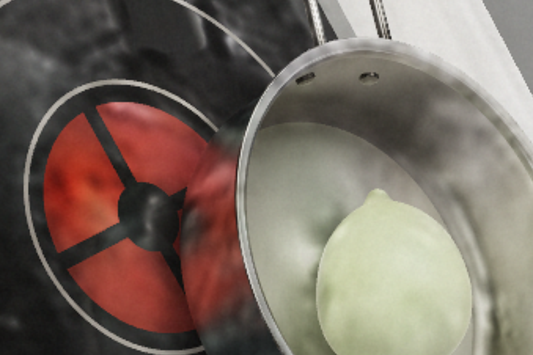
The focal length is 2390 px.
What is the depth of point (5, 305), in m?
0.471
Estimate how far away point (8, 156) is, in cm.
48.3
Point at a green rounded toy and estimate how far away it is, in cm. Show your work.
Position in the image: (385, 247)
Edge pixels: (331, 236), (453, 351)
Size in the image = sqrt((453 - 331)^2 + (351 - 236)^2) = 168 px
True size ≈ 3.6 cm
Depth = focal length * true size / size in the image = 2390 * 3.6 / 168 = 51.2 cm
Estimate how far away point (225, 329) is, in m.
0.490
